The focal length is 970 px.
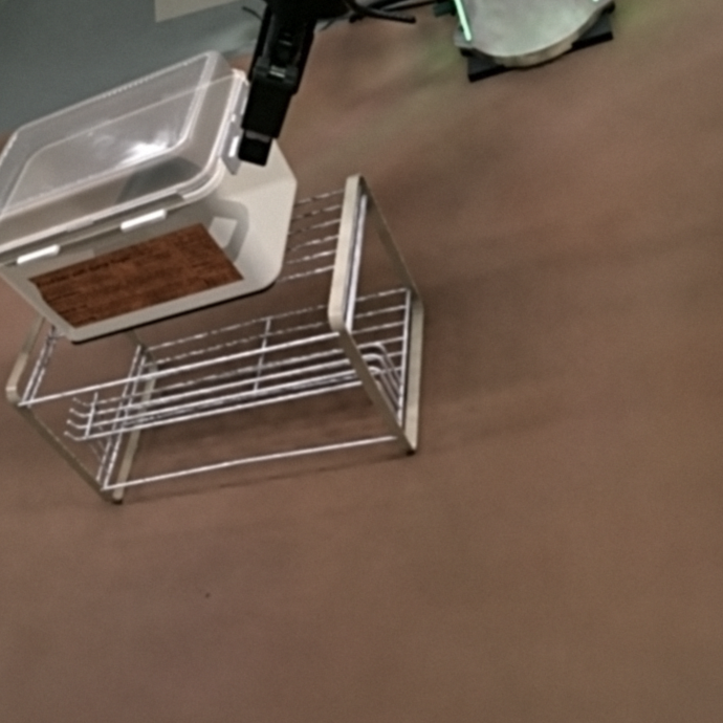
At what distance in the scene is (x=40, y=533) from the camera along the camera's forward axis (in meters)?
0.93

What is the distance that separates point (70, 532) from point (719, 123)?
726mm

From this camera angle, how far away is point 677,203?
34.86 inches

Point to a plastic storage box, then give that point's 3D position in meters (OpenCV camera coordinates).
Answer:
(70, 214), at (-0.208, -0.105, 0.684)

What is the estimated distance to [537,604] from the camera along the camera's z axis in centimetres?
68.8

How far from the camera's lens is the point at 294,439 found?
0.88m

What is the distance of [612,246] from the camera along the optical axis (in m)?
0.88

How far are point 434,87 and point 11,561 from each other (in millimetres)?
713

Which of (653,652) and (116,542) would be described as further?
(116,542)

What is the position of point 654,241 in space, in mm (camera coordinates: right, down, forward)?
(258, -106, 867)

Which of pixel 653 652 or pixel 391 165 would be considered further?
pixel 391 165

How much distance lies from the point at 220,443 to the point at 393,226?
296 millimetres

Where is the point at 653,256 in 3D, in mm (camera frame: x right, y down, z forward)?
(254, -92, 857)

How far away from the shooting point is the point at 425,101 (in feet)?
3.79

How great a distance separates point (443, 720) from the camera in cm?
66.0

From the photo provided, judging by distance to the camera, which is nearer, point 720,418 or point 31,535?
point 720,418

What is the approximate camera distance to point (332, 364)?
0.80m

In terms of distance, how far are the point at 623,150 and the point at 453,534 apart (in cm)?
44.1
